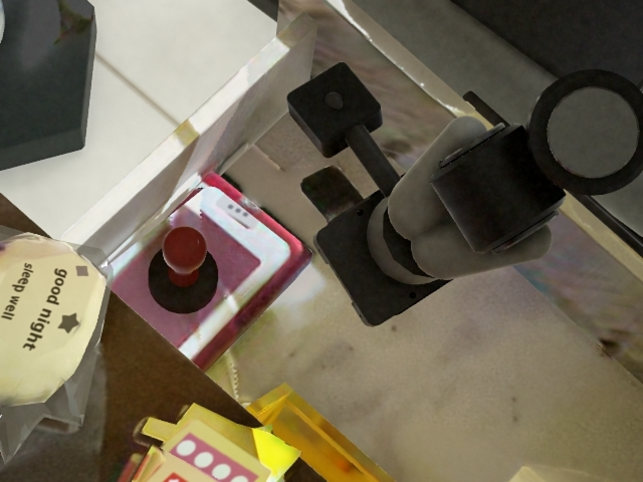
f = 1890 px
what is distance of the surface at x=488, y=427 to the camera
Roughly is fine.
47 inches

Estimate, in the real 3D scene, the distance from the surface at x=11, y=312 to the red stamp at pixel x=173, y=287. Roughly is fine.
12 inches

Estimate how far from the lens the surface at x=65, y=25 is. Roughly is fine.
61 inches

How far does the camera sit from the red stamp at pixel x=173, y=287? Roughly is fine.
46 inches

Which is the more distant of the surface at x=80, y=101 and the surface at x=11, y=312?
The surface at x=80, y=101

How far off is the surface at x=488, y=427 from the surface at x=349, y=350? Roughly is fine.
4 inches

